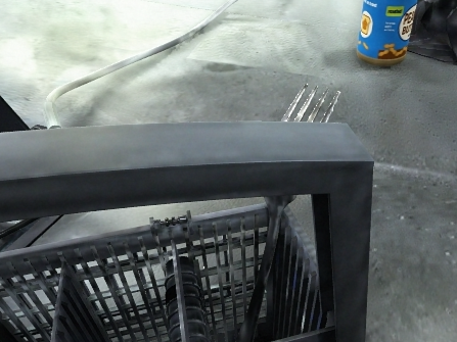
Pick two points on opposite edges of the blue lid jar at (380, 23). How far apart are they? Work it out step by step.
Actual size ≈ 7.1 cm
Endpoints: (360, 21), (411, 27)
Size in pixels = √((411 − 360)² + (27 − 21)²) = 51 px
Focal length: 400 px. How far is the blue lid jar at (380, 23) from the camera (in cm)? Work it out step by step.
Distance from the camera = focal length × actual size ÷ size in pixels = 400 × 7.1 ÷ 51 = 55.7 cm
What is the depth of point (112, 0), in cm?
81.9
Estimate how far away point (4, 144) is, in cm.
7.6
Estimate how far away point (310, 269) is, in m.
0.183
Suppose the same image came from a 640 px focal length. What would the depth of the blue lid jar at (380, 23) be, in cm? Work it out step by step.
Distance from the camera = focal length × actual size ÷ size in pixels = 640 × 7.1 ÷ 51 = 89.1 cm
